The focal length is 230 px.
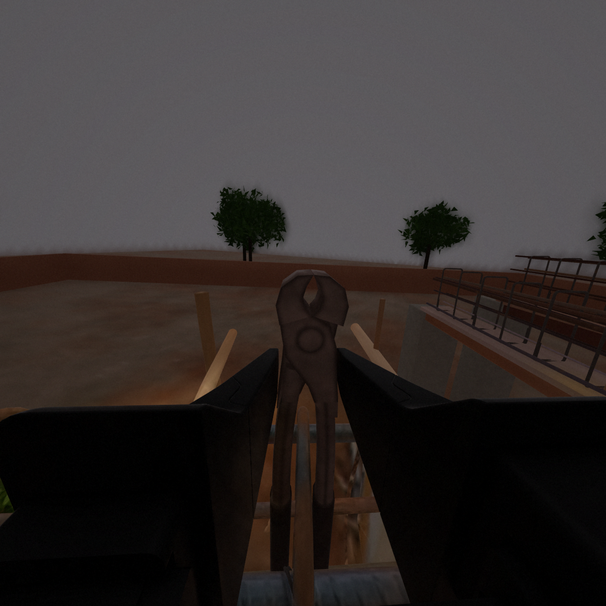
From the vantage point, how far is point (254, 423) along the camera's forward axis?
6.0 cm

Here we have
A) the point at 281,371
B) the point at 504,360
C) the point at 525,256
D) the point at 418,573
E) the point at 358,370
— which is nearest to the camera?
the point at 418,573

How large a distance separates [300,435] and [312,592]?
6.0cm

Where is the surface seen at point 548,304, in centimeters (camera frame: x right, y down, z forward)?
(82.2, 0.6, 76.3)

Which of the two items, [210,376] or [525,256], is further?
[525,256]

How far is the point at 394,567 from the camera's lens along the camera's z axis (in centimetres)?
9.4

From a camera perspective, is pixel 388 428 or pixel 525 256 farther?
pixel 525 256

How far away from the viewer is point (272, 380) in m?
0.084

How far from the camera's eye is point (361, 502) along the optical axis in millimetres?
176

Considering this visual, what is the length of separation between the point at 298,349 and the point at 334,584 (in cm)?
9.0

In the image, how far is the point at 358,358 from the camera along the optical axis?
90 millimetres

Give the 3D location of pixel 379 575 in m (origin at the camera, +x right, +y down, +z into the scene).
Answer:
(0.030, 0.108, 0.090)

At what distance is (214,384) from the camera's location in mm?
961

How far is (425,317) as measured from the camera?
4.575ft

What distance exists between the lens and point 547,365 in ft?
2.412

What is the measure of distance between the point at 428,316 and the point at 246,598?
58.82 inches

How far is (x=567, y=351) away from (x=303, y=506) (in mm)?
1128
